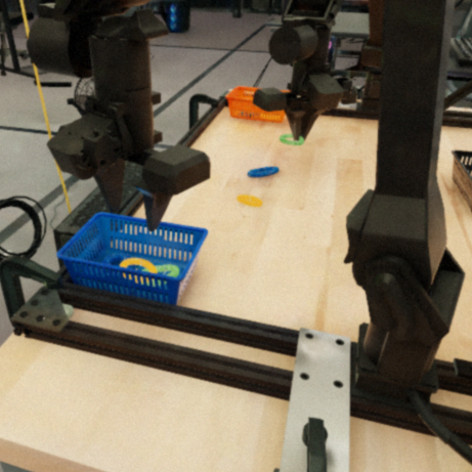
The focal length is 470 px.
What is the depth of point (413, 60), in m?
0.295
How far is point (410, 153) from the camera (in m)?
0.320
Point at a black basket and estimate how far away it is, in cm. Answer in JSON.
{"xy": [463, 185], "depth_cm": 77.3}
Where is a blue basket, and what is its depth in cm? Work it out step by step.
Location: (122, 285)
Edges: (68, 241), (195, 267)
Size in pixels = sqrt((195 - 68)**2 + (267 - 241)**2) = 130 px
Real size ~ 15.7 cm
Distance from the camera = focal length * real size / size in pixels = 470 * 15.7 / 130 = 56.8 cm
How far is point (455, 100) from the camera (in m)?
1.082
